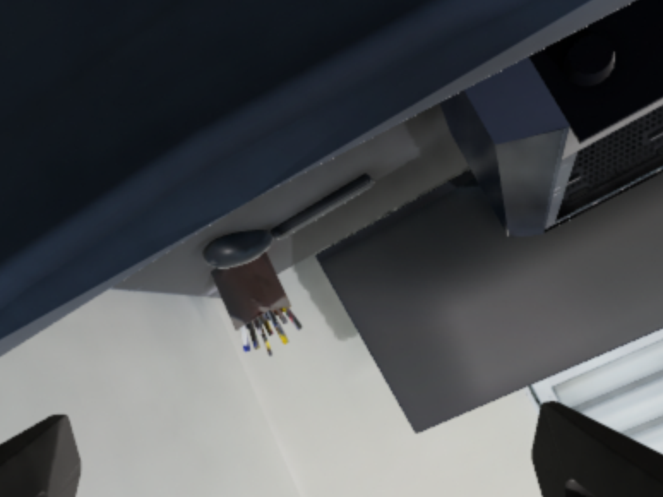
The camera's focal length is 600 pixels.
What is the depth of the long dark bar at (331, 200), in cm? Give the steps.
True span ≈ 16.9 cm
Opposite edges: (272, 236), (371, 178)
Span in the image = sqrt((371 - 272)^2 + (236 - 178)^2) = 115 px
Distance from the camera = focal length * true span / span in the image = 600 * 16.9 / 115 = 88.2 cm
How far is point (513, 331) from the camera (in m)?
0.87
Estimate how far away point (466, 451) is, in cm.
105.9
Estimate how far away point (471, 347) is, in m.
0.89
